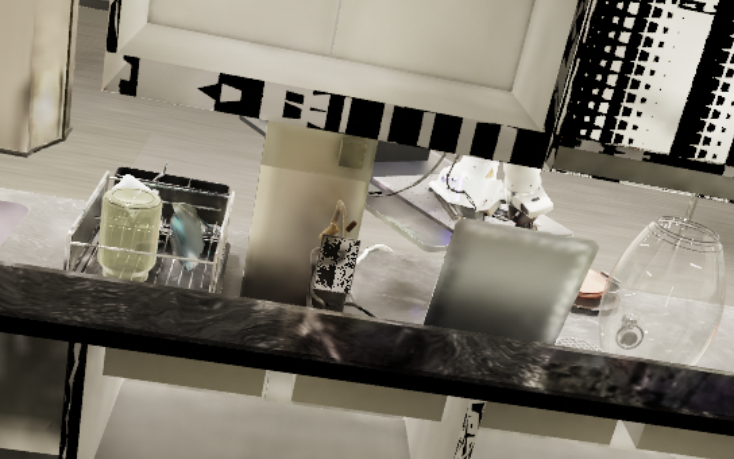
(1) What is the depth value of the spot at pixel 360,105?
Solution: about 5.4 ft
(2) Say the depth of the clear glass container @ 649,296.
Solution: about 6.1 ft
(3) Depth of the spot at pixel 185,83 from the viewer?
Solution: about 5.8 ft
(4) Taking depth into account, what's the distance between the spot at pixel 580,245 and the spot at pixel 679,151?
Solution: about 0.8 ft
